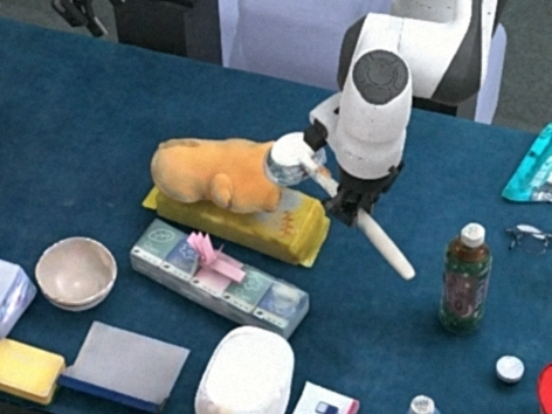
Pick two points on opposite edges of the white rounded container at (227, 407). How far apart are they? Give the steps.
Real size ≈ 12.6 cm
Edge pixels: (203, 375), (287, 403)
Size in pixels = √((287 - 203)² + (403 - 375)²) = 89 px
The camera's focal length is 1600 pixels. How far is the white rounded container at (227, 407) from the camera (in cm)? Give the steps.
Distance = focal length × real size / size in pixels = 1600 × 12.6 / 89 = 226.5 cm
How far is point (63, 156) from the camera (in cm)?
261.3
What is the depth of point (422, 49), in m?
2.006
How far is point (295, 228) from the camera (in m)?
2.441
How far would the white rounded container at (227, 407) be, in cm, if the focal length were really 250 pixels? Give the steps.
Distance = focal length × real size / size in pixels = 250 × 12.6 / 89 = 35.4 cm
